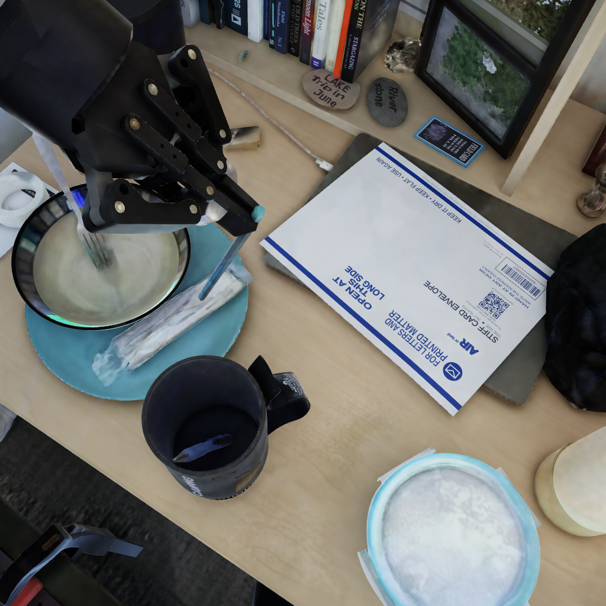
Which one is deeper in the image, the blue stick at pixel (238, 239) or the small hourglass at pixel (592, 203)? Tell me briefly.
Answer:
The small hourglass, I'd say.
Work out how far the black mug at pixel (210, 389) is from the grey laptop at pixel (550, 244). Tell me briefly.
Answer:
Roughly 48.3 cm.
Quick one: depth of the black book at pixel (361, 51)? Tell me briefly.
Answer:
I'd say 85.0 cm.
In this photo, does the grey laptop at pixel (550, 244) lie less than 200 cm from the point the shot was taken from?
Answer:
Yes
